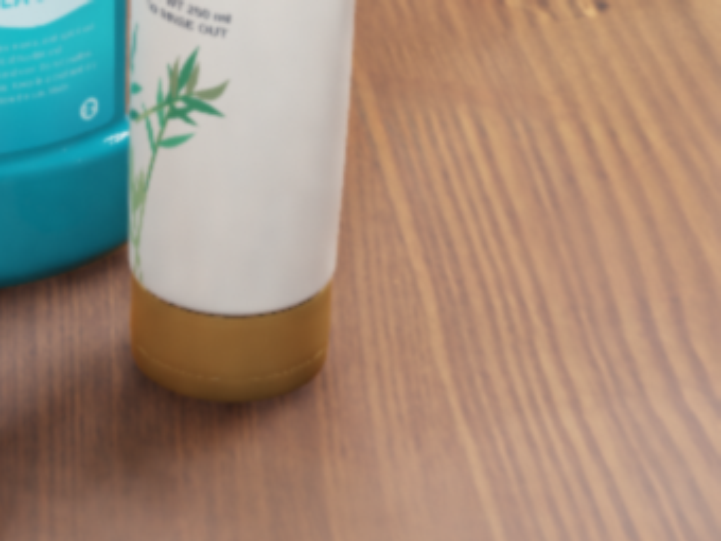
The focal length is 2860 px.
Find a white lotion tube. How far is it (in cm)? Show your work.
Pixel: (251, 162)
Edges: (129, 158), (345, 158)
Size in the image = 345 - 129 = 216 px
True size ≈ 4.9 cm
Depth = focal length · true size / size in the image = 2860 · 4.9 / 216 = 64.9 cm
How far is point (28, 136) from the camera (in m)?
0.681
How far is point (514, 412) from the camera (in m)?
0.660
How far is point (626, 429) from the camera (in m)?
0.655
